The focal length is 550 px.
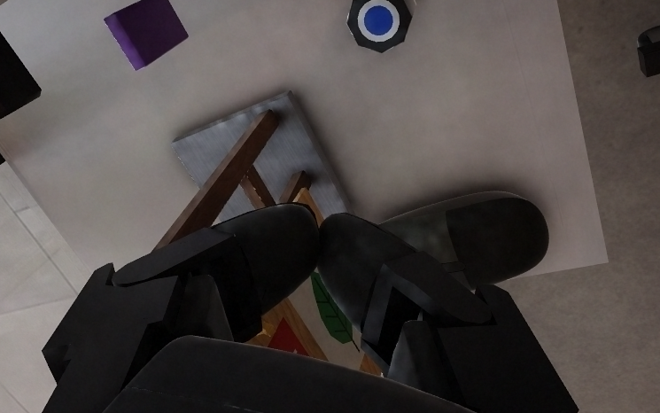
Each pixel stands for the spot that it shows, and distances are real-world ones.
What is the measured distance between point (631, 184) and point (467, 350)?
1162 millimetres

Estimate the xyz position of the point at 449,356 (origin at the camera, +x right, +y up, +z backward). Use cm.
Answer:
(2.2, -2.8, -10.4)

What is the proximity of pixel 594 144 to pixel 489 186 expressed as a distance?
84.1 cm

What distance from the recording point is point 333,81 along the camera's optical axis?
341 millimetres

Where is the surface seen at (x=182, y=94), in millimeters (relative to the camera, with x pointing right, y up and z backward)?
(-98, 74, -367)

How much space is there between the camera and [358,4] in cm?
26.4

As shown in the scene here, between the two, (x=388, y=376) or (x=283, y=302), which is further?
(x=283, y=302)

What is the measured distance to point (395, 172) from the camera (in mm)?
366

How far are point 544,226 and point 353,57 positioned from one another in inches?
6.15

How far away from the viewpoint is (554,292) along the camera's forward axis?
1.287 meters

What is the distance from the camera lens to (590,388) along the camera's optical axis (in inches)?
56.09

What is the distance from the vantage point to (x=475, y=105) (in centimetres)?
33.1

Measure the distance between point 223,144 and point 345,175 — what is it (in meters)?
0.083

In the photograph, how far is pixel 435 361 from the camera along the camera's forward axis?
4.16 inches

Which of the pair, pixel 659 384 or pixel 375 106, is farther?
pixel 659 384

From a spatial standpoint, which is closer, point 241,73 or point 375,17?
point 375,17

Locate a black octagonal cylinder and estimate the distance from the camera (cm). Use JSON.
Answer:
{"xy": [391, 26], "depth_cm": 26.6}

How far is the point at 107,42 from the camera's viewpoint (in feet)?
1.173
